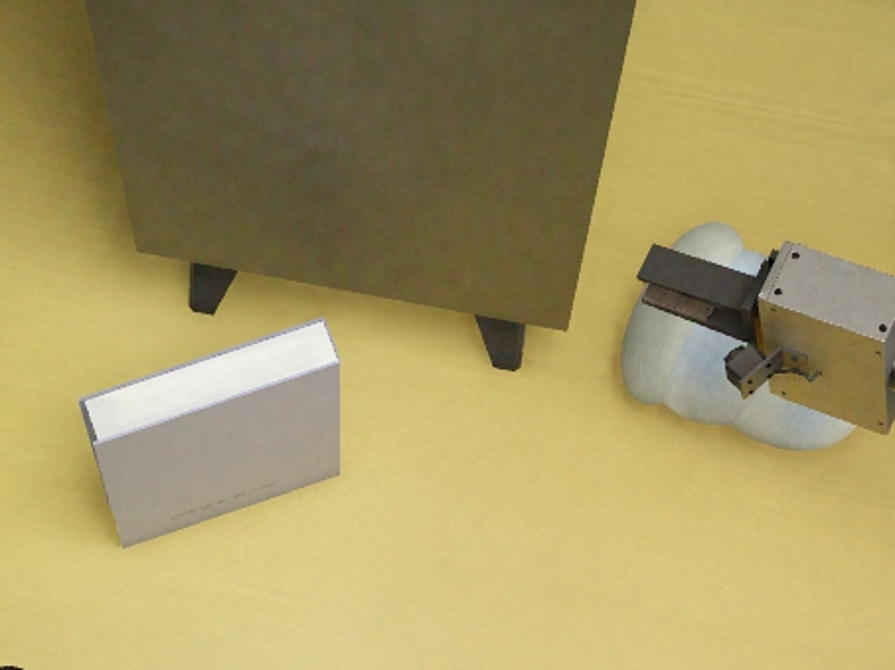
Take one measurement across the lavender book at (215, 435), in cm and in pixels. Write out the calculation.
Physical size: about 17.2 cm
Edges: (98, 474), (339, 394)
Size in the image = sqrt((339 - 98)^2 + (474 - 394)^2) = 254 px
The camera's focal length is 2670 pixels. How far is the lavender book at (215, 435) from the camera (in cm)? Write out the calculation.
Distance = focal length * physical size / size in the image = 2670 * 17.2 / 254 = 180.8 cm
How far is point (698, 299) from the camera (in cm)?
172.0
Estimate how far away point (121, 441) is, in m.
1.745
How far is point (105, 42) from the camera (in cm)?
160.3
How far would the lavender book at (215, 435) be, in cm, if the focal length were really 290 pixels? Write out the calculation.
Distance = focal length * physical size / size in the image = 290 * 17.2 / 254 = 19.6 cm
